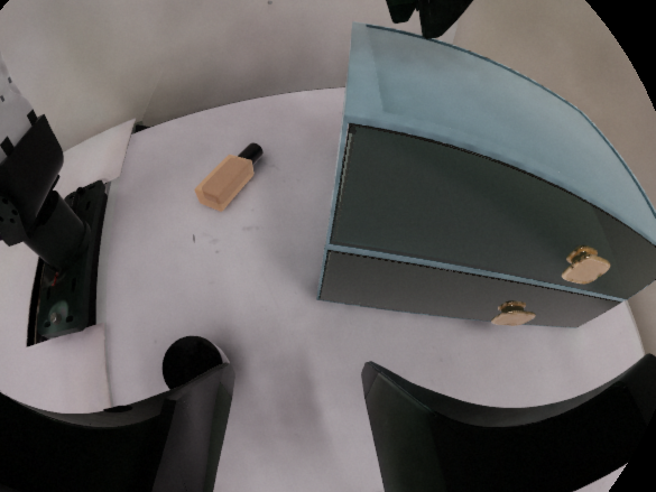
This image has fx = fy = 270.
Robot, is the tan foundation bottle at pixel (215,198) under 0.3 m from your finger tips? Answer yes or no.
yes
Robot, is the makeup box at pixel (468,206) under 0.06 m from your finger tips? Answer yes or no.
no
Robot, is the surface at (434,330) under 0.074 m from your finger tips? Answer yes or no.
no
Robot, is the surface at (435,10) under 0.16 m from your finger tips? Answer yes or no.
no
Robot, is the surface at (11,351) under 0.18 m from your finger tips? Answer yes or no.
no
